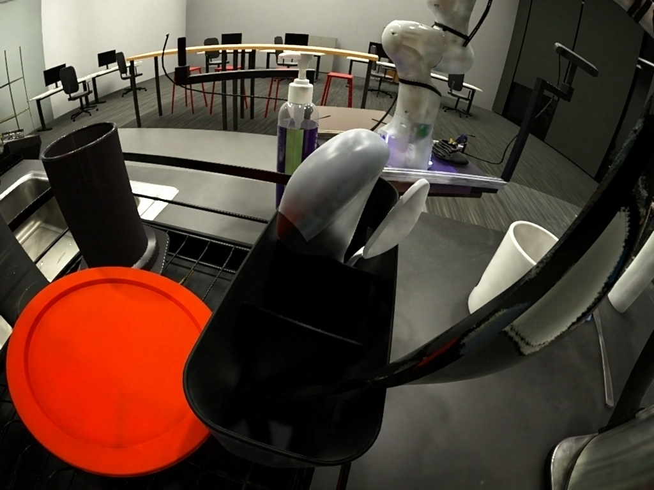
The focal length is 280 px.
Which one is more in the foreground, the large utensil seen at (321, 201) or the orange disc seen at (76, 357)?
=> large utensil
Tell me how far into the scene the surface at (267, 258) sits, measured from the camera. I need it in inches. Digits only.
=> 5
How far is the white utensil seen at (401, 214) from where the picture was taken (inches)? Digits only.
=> 4
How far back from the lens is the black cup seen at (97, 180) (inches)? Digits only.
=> 6
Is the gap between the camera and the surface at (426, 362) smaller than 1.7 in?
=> yes
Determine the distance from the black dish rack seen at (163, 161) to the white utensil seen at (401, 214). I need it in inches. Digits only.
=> 9
